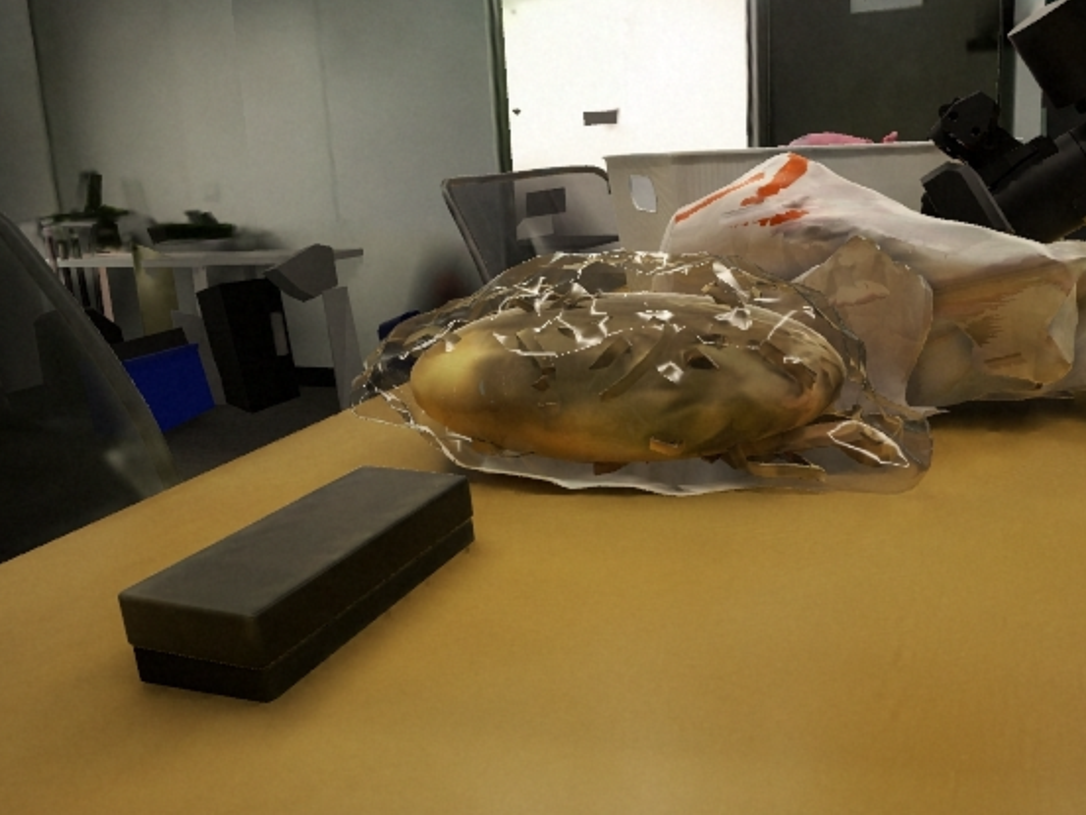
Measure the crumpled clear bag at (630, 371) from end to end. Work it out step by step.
Physical span ~ 23.7 cm
Edges: (363, 365), (867, 378)
Apparent span = sqrt((867 - 363)**2 + (378 - 365)**2) = 504 px
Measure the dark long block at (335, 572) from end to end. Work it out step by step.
Physical span ~ 12.9 cm
Edges: (139, 675), (471, 502)
Apparent span = sqrt((471 - 139)**2 + (675 - 502)**2) = 374 px
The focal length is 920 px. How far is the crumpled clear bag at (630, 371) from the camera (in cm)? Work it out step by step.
Depth = focal length * physical span / apparent span = 920 * 23.7 / 504 = 43.3 cm
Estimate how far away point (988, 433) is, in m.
0.49
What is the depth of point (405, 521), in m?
0.33
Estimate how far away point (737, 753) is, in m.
0.23
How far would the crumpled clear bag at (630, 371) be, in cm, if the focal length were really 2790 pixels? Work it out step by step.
Depth = focal length * physical span / apparent span = 2790 * 23.7 / 504 = 131.2 cm
